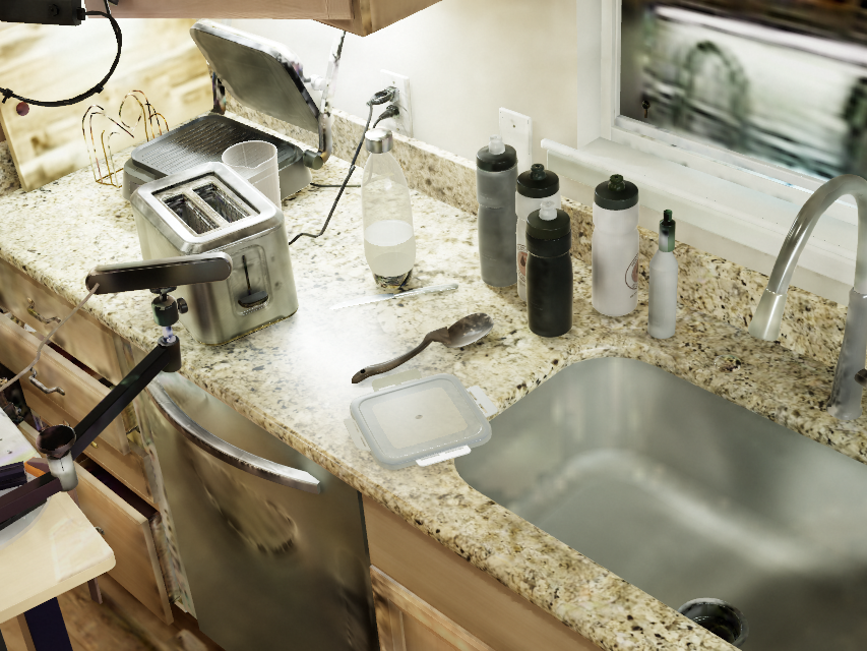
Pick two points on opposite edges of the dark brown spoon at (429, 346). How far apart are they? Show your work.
True size: about 25.3 cm
Edges: (351, 380), (492, 319)
Size in pixels = sqrt((492 - 351)^2 + (380 - 319)^2) = 154 px
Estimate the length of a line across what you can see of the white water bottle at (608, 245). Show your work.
True size: about 7.3 cm
Edges: (591, 245), (639, 245)
Size in pixels = 639 - 591 = 48 px
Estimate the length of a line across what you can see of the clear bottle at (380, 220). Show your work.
True size: about 8.2 cm
Edges: (362, 222), (412, 218)
Size in pixels = sqrt((412 - 362)^2 + (222 - 218)^2) = 50 px
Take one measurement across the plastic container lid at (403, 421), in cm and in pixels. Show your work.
True size: about 21.7 cm
Edges: (350, 436), (488, 398)
Size in pixels = sqrt((488 - 350)^2 + (436 - 398)^2) = 143 px
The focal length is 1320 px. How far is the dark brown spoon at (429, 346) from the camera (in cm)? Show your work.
Distance = focal length * true size / size in pixels = 1320 * 25.3 / 154 = 216.9 cm
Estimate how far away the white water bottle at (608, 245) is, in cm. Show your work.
Distance = focal length * true size / size in pixels = 1320 * 7.3 / 48 = 200.8 cm
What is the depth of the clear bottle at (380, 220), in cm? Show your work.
Distance = focal length * true size / size in pixels = 1320 * 8.2 / 50 = 216.5 cm
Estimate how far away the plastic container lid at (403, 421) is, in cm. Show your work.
Distance = focal length * true size / size in pixels = 1320 * 21.7 / 143 = 200.3 cm
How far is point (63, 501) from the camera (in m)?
1.896
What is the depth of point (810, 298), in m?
1.940
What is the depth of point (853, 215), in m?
1.907
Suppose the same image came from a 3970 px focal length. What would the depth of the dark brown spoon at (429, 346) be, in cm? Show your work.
Distance = focal length * true size / size in pixels = 3970 * 25.3 / 154 = 652.2 cm
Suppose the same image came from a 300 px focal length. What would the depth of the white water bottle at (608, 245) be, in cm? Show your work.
Distance = focal length * true size / size in pixels = 300 * 7.3 / 48 = 45.6 cm
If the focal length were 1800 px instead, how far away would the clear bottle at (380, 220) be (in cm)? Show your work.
Distance = focal length * true size / size in pixels = 1800 * 8.2 / 50 = 295.2 cm
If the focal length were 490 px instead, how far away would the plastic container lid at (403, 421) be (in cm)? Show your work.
Distance = focal length * true size / size in pixels = 490 * 21.7 / 143 = 74.4 cm
